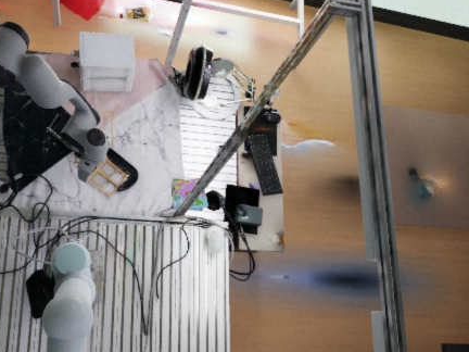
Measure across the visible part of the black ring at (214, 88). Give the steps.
Physical size ≈ 31.8 cm
Edges: (199, 115), (231, 59)
Apparent size = √((231 − 199)² + (115 − 59)²) = 64 px
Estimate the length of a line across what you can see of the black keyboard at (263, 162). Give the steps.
Physical size ≈ 30.8 cm
Edges: (255, 136), (273, 194)
Apparent size = √((273 − 255)² + (194 − 136)²) = 61 px
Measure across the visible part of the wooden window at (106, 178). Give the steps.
Physical size ≈ 13.4 cm
Edges: (98, 188), (117, 166)
Apparent size = √((117 − 98)² + (188 − 166)²) = 29 px
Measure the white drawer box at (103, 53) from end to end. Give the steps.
Physical size ≈ 26.2 cm
Edges: (102, 91), (104, 32)
Apparent size = √((104 − 102)² + (91 − 32)²) = 59 px
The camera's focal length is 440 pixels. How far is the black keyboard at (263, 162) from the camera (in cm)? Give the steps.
Depth = focal length × physical size ÷ apparent size = 440 × 30.8 ÷ 61 = 222.2 cm
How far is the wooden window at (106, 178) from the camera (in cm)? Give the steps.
Depth = focal length × physical size ÷ apparent size = 440 × 13.4 ÷ 29 = 203.3 cm
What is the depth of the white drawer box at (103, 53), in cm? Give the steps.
Depth = focal length × physical size ÷ apparent size = 440 × 26.2 ÷ 59 = 195.4 cm
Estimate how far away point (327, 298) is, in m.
2.893
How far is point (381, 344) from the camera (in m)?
1.041
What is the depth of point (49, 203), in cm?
192.5
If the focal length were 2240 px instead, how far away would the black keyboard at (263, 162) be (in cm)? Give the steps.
Depth = focal length × physical size ÷ apparent size = 2240 × 30.8 ÷ 61 = 1131.0 cm
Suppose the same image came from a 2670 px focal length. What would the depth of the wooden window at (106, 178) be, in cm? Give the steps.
Depth = focal length × physical size ÷ apparent size = 2670 × 13.4 ÷ 29 = 1233.7 cm
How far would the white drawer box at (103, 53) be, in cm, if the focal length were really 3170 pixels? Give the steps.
Depth = focal length × physical size ÷ apparent size = 3170 × 26.2 ÷ 59 = 1407.7 cm
